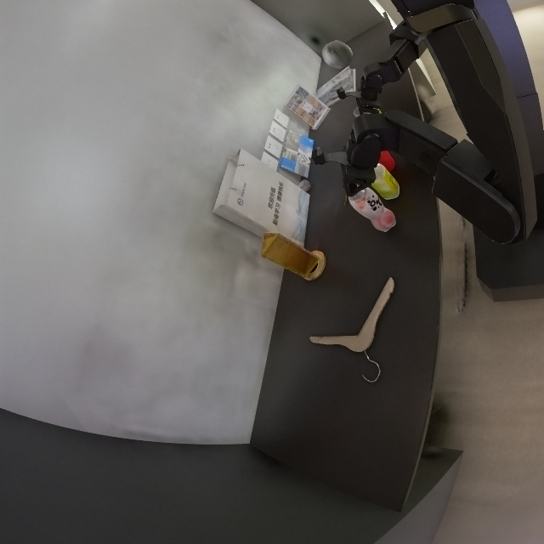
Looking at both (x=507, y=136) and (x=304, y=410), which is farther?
(x=304, y=410)

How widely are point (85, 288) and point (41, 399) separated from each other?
1.095ft

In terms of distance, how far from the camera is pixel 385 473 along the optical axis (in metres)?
0.479

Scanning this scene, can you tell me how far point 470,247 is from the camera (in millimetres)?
1146

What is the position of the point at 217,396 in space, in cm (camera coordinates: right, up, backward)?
(-17.8, -40.5, -80.6)

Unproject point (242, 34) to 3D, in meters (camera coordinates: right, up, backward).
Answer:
(-0.160, 1.293, -1.071)

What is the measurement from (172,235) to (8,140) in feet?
2.045

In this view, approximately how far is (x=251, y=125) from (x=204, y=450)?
48.24 inches

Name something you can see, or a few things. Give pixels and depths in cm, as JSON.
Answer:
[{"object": "pink drink bottle", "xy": [373, 202], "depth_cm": 62.7}, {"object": "white paper bag", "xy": [246, 180], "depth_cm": 86.9}, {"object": "golden display stand", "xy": [274, 249], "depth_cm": 80.0}, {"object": "beige coat hanger", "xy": [370, 328], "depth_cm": 67.2}]

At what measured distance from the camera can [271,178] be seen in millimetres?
960

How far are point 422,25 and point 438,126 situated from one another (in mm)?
1784

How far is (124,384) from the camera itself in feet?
2.062

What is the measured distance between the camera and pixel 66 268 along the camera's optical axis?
0.568 meters

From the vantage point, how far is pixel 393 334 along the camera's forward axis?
24.45 inches

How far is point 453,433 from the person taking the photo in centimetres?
89.4

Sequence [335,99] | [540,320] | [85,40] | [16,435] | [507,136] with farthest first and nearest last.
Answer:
[335,99]
[540,320]
[85,40]
[16,435]
[507,136]

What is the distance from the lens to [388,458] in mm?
493

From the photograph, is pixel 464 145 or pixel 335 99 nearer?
pixel 464 145
